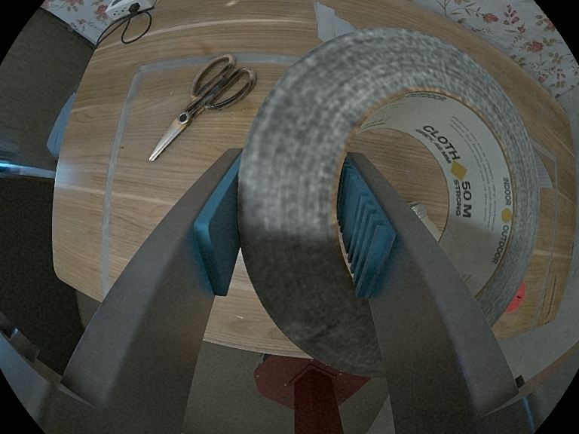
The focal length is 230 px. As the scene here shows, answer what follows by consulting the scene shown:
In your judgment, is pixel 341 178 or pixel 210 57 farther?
pixel 210 57

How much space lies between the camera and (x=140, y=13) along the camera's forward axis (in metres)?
0.288

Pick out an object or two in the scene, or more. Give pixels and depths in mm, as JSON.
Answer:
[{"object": "grey duct tape roll", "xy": [321, 114], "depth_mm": 56}]

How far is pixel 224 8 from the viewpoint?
0.956ft

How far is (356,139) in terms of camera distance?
299mm

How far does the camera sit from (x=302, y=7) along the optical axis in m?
0.290

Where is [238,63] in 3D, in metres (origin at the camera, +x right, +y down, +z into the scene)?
(-0.082, -0.246, 0.297)

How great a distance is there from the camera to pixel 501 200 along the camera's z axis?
0.065 metres

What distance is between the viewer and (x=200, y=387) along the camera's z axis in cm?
122.6

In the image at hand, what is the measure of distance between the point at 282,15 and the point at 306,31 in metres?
0.063

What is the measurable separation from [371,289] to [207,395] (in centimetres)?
187.2

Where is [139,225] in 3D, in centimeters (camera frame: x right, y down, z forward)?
(-24.3, 1.4, 30.8)

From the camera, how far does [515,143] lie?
0.055m

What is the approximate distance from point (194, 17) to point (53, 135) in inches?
52.53

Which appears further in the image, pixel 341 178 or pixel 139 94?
pixel 139 94

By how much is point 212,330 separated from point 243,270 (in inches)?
4.72

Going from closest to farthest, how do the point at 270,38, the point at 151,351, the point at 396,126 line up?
the point at 151,351 < the point at 396,126 < the point at 270,38

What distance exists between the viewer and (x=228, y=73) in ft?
0.976
